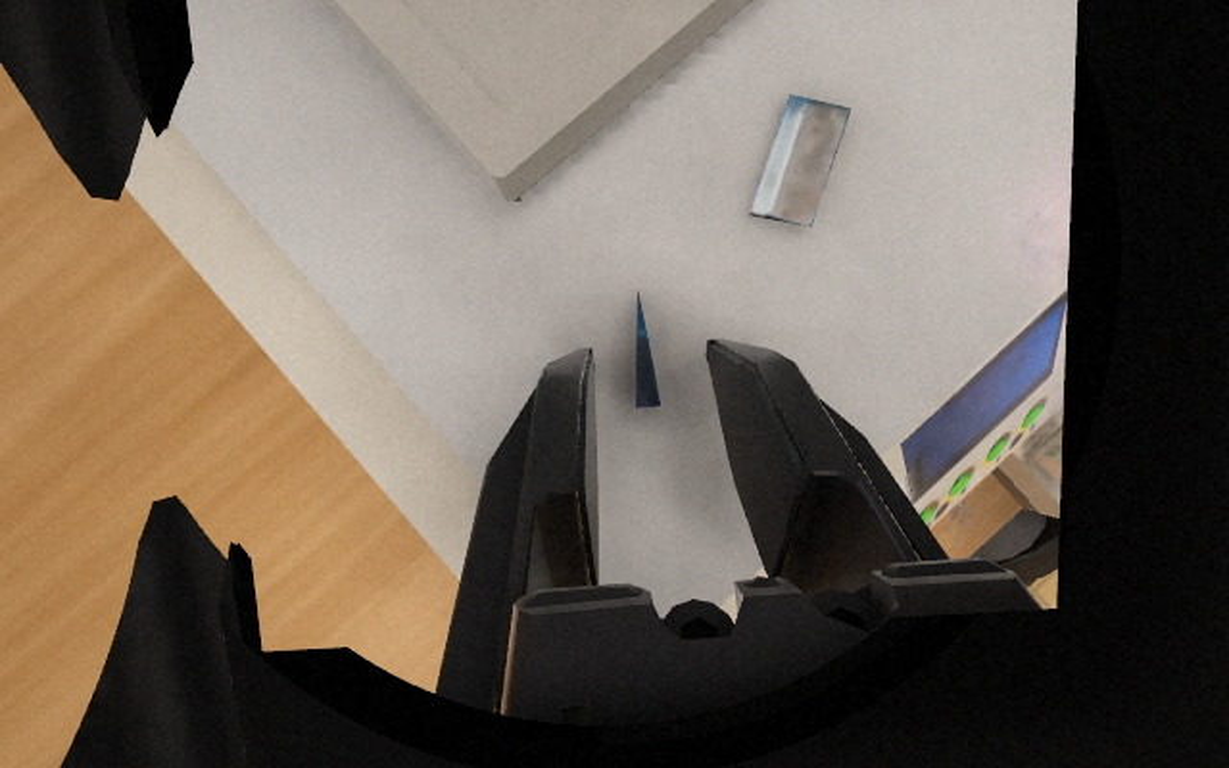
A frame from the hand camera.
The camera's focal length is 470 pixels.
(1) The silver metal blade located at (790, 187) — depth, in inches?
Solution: 5.3 in
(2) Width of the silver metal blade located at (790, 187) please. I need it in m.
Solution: 0.018 m
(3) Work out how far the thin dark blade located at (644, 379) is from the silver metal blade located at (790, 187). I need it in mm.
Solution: 70 mm
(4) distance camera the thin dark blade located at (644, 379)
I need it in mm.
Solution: 128 mm
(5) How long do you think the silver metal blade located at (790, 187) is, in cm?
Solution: 3.7 cm
